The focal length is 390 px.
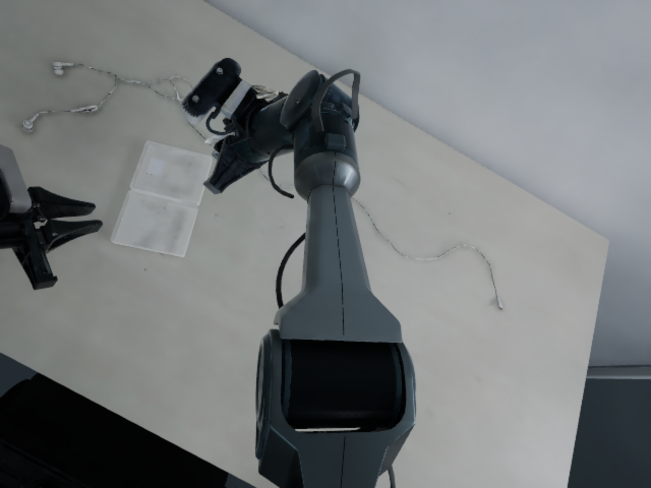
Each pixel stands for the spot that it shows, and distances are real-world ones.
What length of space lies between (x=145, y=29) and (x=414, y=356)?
0.76 metres

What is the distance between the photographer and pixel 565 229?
804mm

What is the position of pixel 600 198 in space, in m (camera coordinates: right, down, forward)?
(0.525, -0.086, 0.742)

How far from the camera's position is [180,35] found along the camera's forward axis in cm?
73.8

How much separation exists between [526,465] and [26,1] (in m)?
1.16

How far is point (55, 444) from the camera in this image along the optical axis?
0.93 meters

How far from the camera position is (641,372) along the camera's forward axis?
3.913 feet

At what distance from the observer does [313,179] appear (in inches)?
12.28

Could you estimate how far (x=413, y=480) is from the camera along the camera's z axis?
1.920 ft

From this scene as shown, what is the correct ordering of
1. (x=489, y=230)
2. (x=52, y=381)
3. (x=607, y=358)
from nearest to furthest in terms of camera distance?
(x=489, y=230), (x=52, y=381), (x=607, y=358)

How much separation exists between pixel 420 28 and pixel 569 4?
20.5 cm

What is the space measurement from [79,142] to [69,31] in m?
0.23

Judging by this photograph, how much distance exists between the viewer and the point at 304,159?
317mm

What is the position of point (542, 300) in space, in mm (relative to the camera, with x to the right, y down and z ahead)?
(412, 107, 737)

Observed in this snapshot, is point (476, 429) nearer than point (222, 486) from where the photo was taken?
Yes

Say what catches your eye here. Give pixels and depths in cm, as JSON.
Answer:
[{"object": "white rectangular case", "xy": [177, 175], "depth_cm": 64.8}]

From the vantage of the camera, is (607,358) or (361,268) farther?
(607,358)

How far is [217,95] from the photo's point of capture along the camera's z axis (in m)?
0.42
